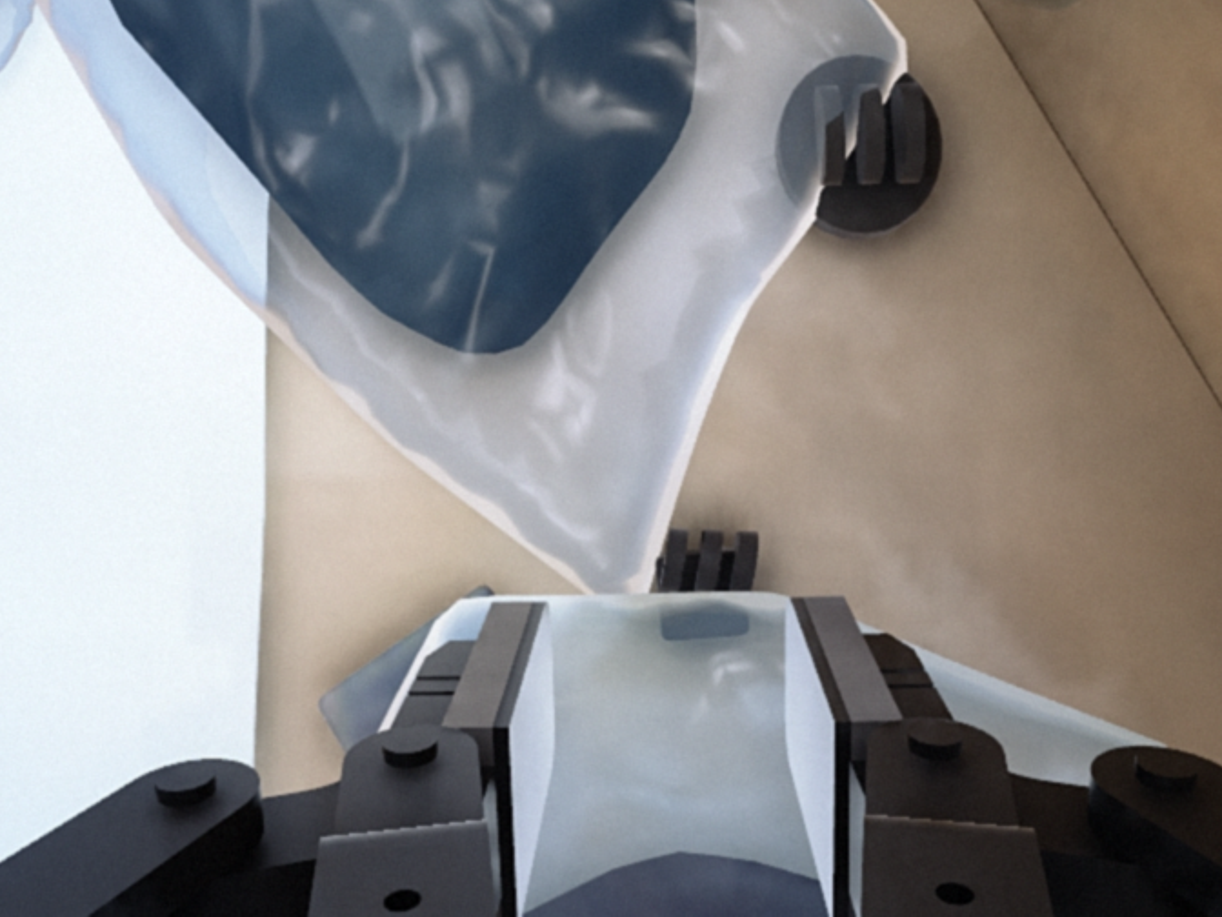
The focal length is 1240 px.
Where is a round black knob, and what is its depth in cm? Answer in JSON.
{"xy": [890, 193], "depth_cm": 19.3}
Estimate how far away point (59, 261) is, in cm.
20.2
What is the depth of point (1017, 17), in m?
0.19
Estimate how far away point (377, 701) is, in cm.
19.8
